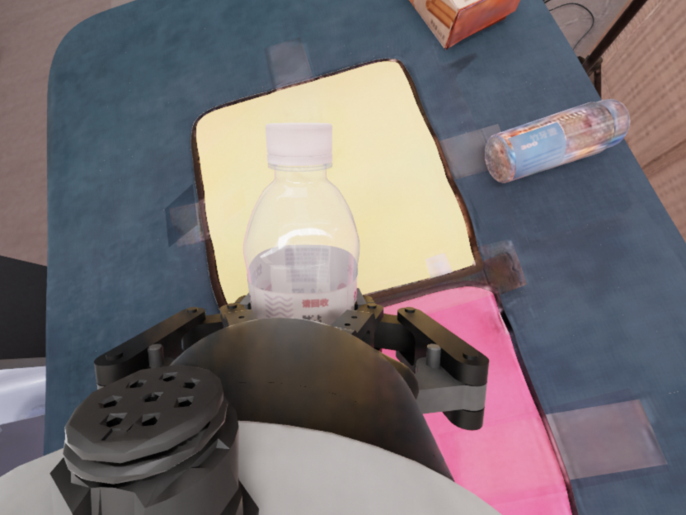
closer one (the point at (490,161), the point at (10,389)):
The point at (490,161)
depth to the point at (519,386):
310 mm
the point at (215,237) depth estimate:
371 mm
